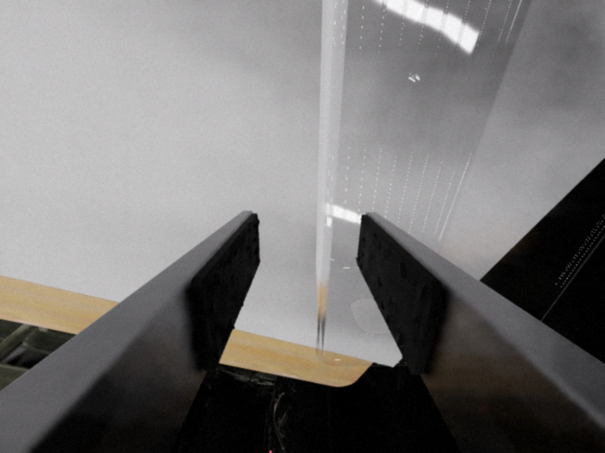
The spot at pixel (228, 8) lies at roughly 10.4 cm from the camera.
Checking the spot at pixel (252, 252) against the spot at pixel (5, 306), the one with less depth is the spot at pixel (252, 252).
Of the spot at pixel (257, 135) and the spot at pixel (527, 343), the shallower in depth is the spot at pixel (527, 343).
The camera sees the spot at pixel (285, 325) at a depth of 21.2 cm.
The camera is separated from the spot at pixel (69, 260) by 17.7 cm.
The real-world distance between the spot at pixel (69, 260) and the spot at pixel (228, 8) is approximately 21.1 cm.
